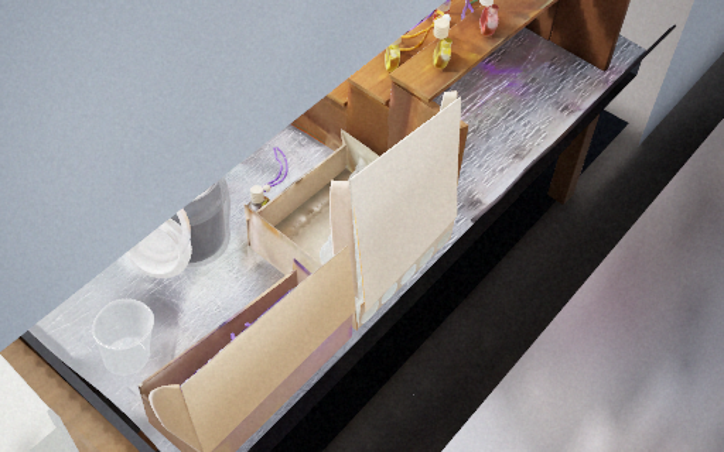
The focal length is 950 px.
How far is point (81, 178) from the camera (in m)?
0.628
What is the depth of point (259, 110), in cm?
75.8
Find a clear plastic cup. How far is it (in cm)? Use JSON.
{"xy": [112, 331], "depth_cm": 122.6}
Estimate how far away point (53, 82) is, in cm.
56.1
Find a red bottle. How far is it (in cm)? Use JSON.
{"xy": [487, 23], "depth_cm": 130.9}
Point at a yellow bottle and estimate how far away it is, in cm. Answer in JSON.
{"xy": [443, 54], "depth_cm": 125.8}
